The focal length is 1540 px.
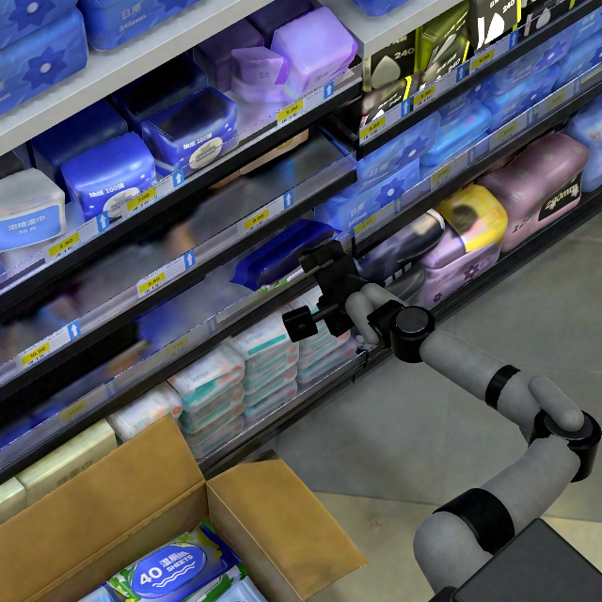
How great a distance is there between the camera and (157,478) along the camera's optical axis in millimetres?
2354

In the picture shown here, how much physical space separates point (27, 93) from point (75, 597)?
949mm

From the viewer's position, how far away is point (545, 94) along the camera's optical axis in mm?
2605

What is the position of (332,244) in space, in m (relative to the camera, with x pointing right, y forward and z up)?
(0.047, 2.284, 0.084)

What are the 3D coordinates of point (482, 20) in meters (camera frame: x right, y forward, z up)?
(0.259, 2.210, 0.402)

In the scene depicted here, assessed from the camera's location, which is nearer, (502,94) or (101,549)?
(101,549)

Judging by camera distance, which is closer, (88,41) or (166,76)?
(88,41)

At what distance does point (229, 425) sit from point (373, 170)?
510mm

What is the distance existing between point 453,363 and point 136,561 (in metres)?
0.636

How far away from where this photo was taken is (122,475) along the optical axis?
2.327 meters

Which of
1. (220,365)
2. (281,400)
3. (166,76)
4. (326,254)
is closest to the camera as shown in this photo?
(166,76)

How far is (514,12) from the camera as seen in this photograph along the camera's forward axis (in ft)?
7.459

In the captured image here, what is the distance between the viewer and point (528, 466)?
1.909 m

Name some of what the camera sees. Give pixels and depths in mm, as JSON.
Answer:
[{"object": "lilac tissue pack", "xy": [256, 68], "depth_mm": 2074}]

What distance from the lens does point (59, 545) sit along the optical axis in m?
2.295

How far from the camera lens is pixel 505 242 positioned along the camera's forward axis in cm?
277.7

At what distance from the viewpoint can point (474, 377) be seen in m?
2.083

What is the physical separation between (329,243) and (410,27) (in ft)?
1.144
